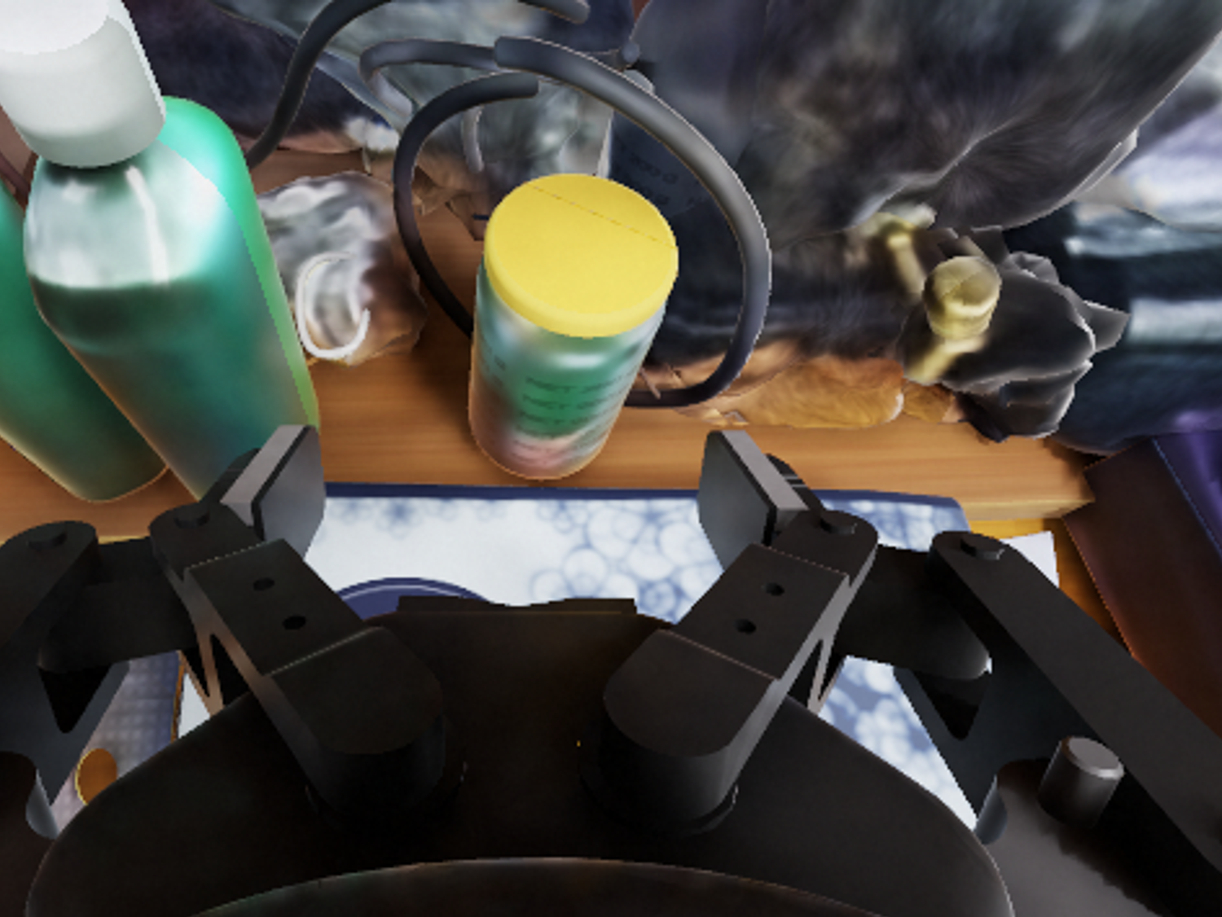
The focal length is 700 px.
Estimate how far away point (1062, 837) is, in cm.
6.8
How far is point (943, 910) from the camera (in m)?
0.054
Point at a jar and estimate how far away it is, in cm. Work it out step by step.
Pixel: (534, 433)
Endpoints: (471, 359), (625, 398)
Size in the image = √((625 - 471)² + (398 - 359)²) = 159 px
Actual size ≈ 6.1 cm
Distance from the camera = focal length × actual size / size in the image = 700 × 6.1 / 159 = 26.9 cm
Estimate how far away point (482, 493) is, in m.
0.249
